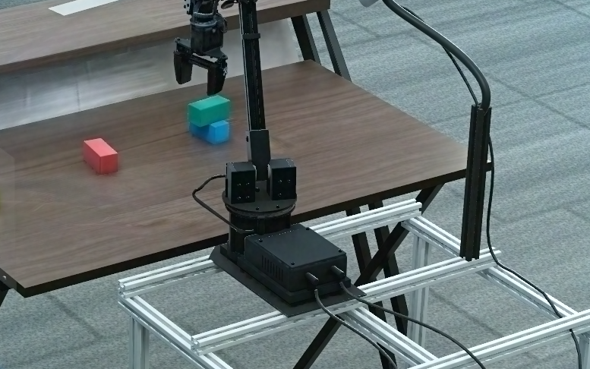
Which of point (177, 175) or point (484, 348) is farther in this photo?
point (177, 175)

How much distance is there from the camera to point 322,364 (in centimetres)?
430.1

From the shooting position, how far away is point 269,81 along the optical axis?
12.050 ft

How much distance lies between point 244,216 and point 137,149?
1.349 feet

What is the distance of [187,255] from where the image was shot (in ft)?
15.386

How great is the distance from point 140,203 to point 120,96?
1.236 feet

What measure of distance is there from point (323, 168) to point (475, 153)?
1.214 ft

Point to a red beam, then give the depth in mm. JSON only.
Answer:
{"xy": [103, 159], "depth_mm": 3317}

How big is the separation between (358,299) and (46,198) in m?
0.527

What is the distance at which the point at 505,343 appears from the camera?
2.930 metres

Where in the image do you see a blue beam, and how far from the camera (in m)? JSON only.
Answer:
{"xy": [216, 130], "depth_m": 3.429}

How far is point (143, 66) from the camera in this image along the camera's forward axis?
3.609 meters

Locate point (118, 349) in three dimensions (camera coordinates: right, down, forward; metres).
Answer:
(-0.333, 0.312, 4.323)

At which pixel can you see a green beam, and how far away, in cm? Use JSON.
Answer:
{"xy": [219, 105], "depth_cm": 343.6}

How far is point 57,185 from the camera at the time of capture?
3287 millimetres

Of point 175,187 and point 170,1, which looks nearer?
point 175,187

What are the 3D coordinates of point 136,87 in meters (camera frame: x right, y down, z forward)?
(-0.250, -0.152, 3.596)

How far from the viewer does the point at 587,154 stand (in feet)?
17.170

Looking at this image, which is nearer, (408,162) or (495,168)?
(408,162)

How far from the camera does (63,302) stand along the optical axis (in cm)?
448.4
